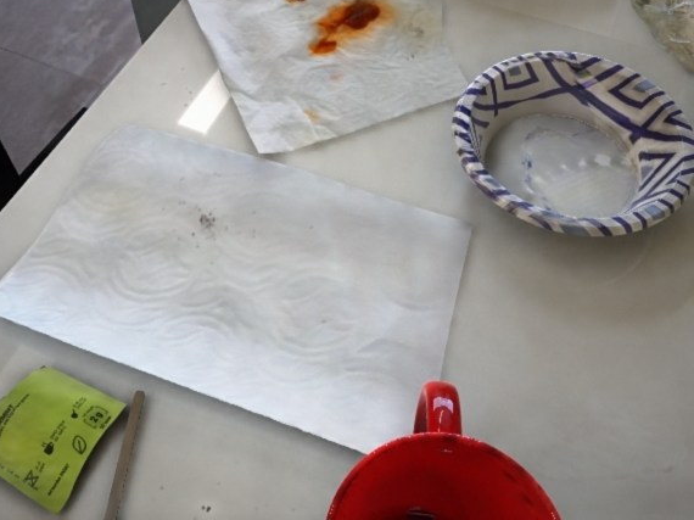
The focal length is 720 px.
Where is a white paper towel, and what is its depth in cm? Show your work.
Pixel: (211, 233)
Edge pixels: (59, 205), (445, 348)
Size in pixels = √((445 - 59)² + (348 - 205)²) = 412 px
Physical size ≈ 26.4 cm
Distance = focal length × physical size / size in pixels = 720 × 26.4 / 412 = 46.1 cm
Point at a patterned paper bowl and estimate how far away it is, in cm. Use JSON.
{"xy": [520, 113], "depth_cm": 51.0}
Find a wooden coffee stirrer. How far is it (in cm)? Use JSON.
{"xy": [115, 492], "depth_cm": 37.0}
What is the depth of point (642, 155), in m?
0.48
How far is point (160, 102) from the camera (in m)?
0.53
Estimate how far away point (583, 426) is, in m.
0.39
